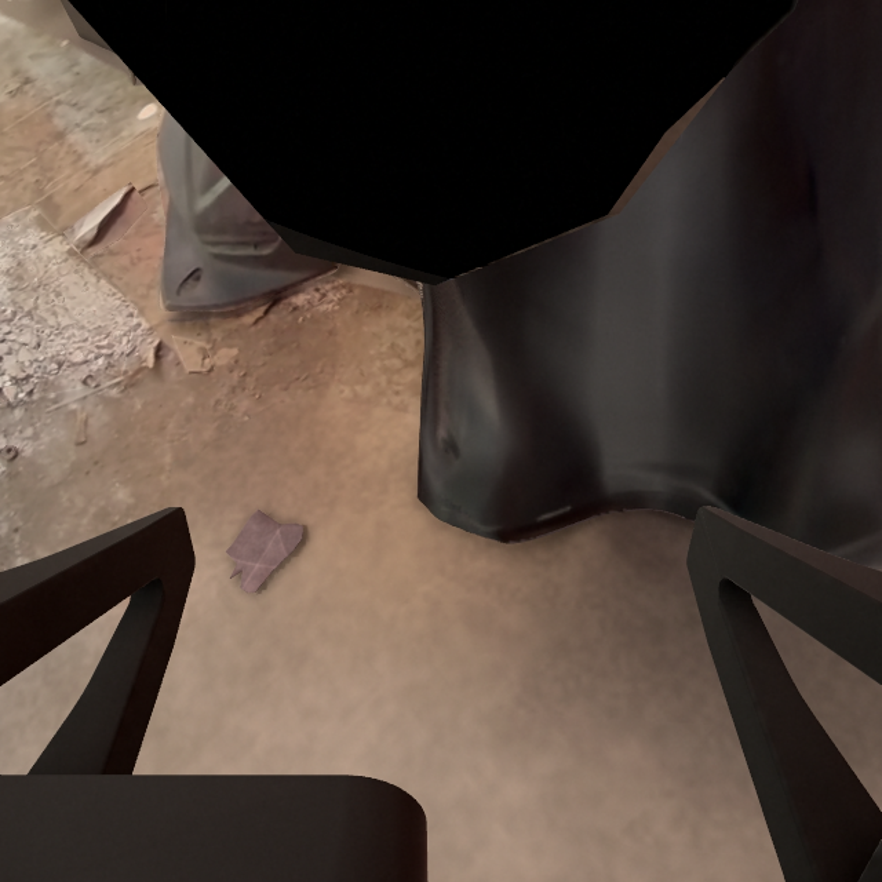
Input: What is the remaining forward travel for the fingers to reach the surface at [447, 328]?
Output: approx. 42cm
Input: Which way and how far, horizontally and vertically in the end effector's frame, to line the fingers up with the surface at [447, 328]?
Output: 1cm to the right, 11cm down
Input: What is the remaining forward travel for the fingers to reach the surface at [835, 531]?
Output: approx. 22cm
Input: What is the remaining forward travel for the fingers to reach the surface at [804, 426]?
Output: approx. 29cm
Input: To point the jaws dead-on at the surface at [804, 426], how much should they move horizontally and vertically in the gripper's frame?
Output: 24cm to the right, 13cm down
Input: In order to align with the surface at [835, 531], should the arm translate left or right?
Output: right
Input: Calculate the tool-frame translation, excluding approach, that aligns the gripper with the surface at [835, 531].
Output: 24cm to the right, 16cm down
